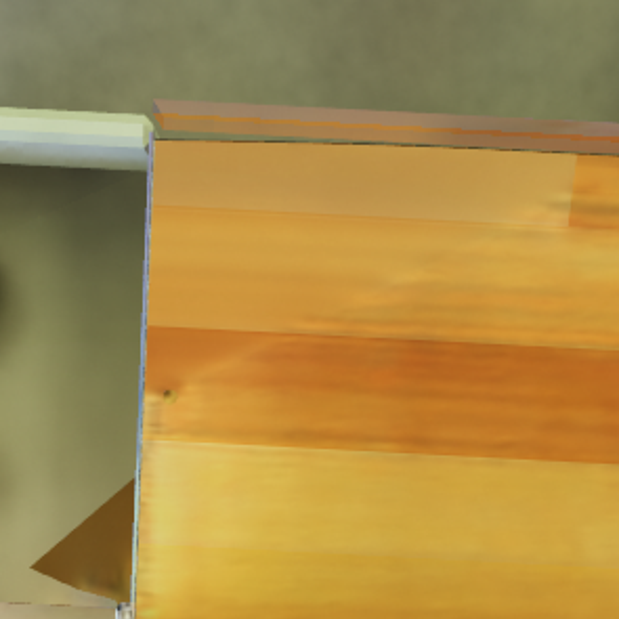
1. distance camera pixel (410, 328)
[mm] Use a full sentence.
Pixel (410, 328) appears at a camera distance of 255 mm.
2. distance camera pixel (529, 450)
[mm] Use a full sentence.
Pixel (529, 450) appears at a camera distance of 261 mm.
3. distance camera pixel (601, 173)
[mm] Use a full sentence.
Pixel (601, 173) appears at a camera distance of 258 mm.
